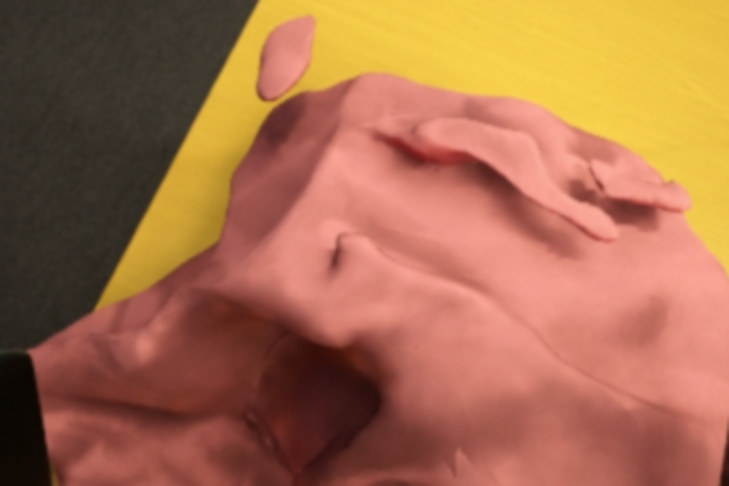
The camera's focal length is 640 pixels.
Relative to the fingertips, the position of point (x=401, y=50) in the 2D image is higher.
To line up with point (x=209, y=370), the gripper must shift left.
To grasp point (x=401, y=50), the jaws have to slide right.
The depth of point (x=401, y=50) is 271 millimeters.
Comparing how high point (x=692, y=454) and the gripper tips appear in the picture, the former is lower.
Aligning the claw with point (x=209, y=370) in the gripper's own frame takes 36 millimeters to the left and 21 millimeters down.
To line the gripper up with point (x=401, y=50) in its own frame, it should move 16 millimeters to the right and 51 millimeters up.
